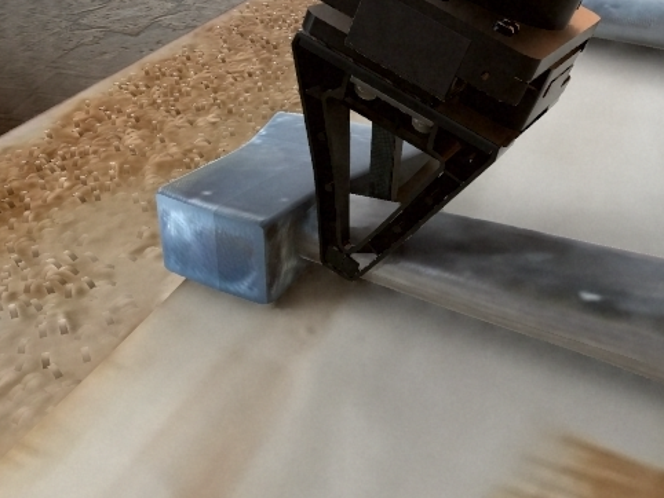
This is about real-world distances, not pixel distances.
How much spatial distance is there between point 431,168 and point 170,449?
17.3cm

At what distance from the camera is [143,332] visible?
27.7cm

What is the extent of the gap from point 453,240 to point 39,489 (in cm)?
14.3

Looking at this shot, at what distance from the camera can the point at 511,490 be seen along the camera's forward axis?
8.64 inches

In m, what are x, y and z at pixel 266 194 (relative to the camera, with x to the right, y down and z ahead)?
(-0.023, -0.019, 0.284)

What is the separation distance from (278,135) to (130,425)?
14.8cm

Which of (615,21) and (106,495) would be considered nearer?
(106,495)

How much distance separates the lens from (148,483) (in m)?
0.228

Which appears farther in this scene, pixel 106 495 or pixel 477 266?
pixel 477 266

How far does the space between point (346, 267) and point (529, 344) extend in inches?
2.61

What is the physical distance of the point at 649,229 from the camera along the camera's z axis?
311 mm

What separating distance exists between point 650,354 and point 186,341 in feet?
0.483

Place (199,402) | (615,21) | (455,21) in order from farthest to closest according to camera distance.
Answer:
(615,21) > (199,402) > (455,21)

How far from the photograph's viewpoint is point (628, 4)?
0.426 m

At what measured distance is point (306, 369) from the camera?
0.260 m

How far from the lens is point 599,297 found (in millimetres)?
238

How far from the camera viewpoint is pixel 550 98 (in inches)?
9.75

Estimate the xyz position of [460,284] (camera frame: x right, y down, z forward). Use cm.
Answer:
(4.1, 1.1, 25.3)

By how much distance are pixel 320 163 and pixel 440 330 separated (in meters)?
0.069

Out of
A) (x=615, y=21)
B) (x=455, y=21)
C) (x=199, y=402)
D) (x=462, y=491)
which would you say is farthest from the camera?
(x=615, y=21)

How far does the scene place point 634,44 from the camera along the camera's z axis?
44.8 cm

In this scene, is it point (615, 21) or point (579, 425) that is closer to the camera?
point (579, 425)

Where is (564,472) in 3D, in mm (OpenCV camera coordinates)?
(65, 63, 223)
